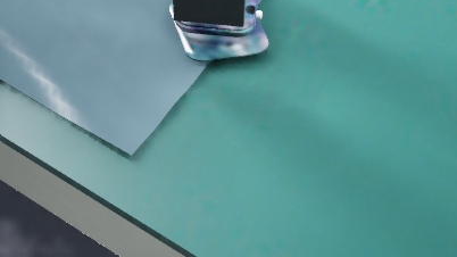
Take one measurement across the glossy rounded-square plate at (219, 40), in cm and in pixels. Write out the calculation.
Real span: about 3.9 cm
Endpoints: (181, 40), (268, 40)
Apparent span = 268 - 181 = 87 px
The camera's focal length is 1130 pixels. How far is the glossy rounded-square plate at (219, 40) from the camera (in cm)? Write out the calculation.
Depth = focal length * real span / apparent span = 1130 * 3.9 / 87 = 50.7 cm
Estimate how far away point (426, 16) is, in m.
0.536
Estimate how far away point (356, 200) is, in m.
0.442
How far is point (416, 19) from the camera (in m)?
0.533
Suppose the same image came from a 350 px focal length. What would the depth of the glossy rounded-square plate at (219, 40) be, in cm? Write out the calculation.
Depth = focal length * real span / apparent span = 350 * 3.9 / 87 = 15.7 cm
